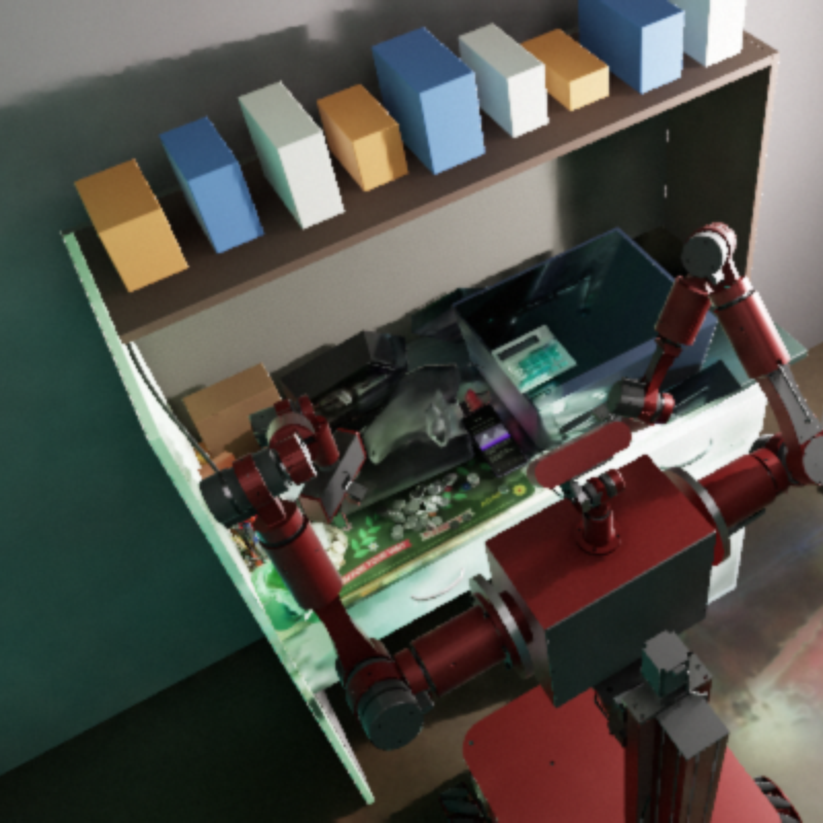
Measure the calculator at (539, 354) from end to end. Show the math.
Physical span ≈ 13.1 cm
Opposite edges: (506, 372), (561, 344)
Apparent span = sqrt((561 - 506)^2 + (372 - 344)^2) = 62 px
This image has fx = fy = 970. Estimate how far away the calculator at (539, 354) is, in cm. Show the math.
Distance from the camera = focal length * physical span / apparent span = 970 * 13.1 / 62 = 205.0 cm
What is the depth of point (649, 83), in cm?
181.8
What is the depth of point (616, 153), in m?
2.278
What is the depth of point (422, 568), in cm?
196.2
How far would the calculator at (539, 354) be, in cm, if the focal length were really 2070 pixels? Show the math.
Distance from the camera = focal length * physical span / apparent span = 2070 * 13.1 / 62 = 437.4 cm
